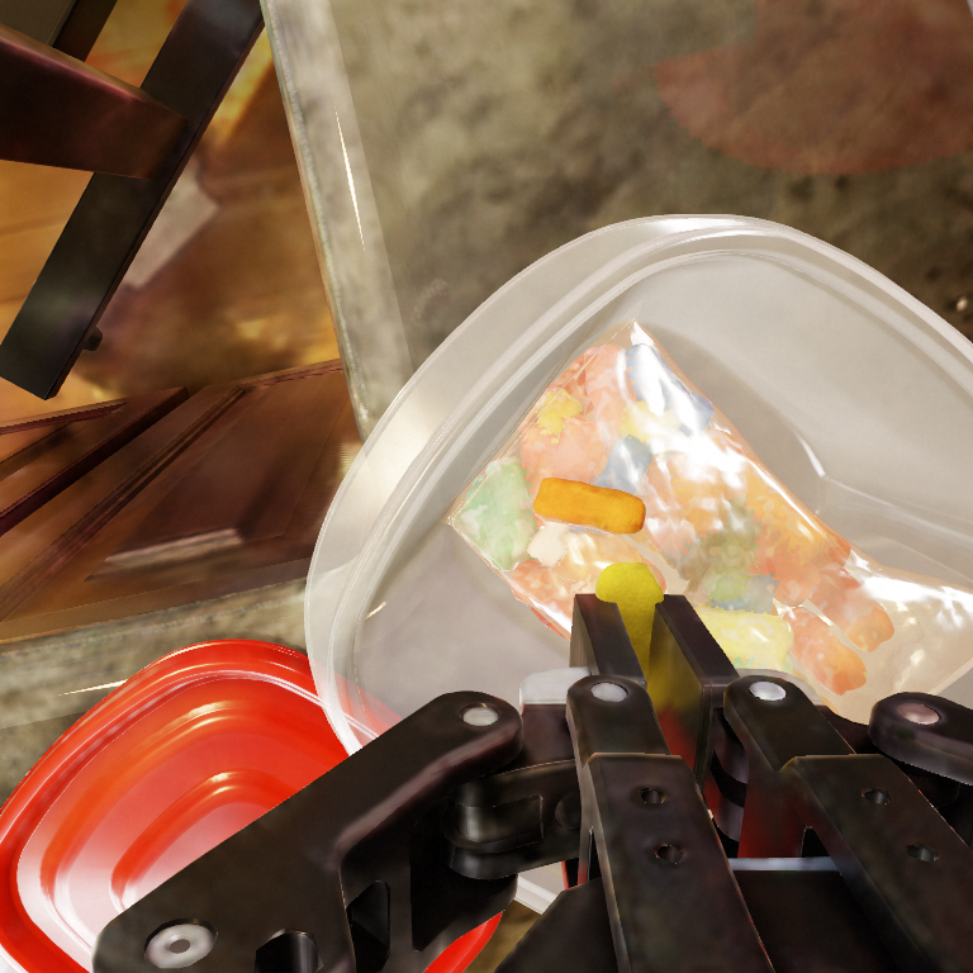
The side offset from the fingertips to the small orange stick seen at [565, 508] works out to 0.3 centimetres left.
Along the tool axis, the small orange stick seen at [565, 508] sits beyond the tool tip by 6.9 centimetres.
For the arm to point straight at the small orange stick seen at [565, 508], its up/down shift in the gripper's own frame is 0.6 centimetres up.
